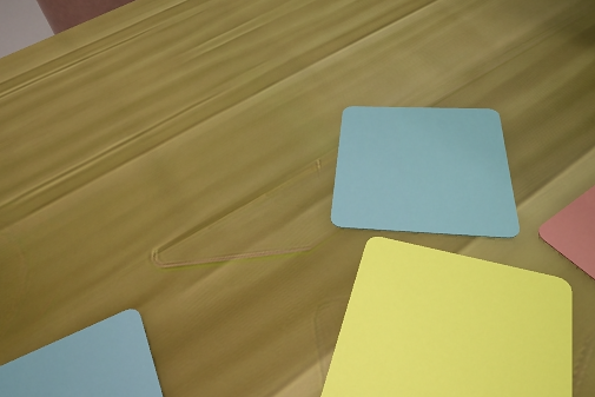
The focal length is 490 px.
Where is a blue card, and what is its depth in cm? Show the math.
Pixel: (418, 177)
Edges: (336, 164), (509, 174)
Size in pixels = √((509 - 336)² + (174 - 164)²) = 173 px
Actual size ≈ 7.8 cm
Distance from the camera = focal length · actual size / size in pixels = 490 · 7.8 / 173 = 22.1 cm
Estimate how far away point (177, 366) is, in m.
0.18
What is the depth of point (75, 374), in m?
0.18
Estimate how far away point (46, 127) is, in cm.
28.3
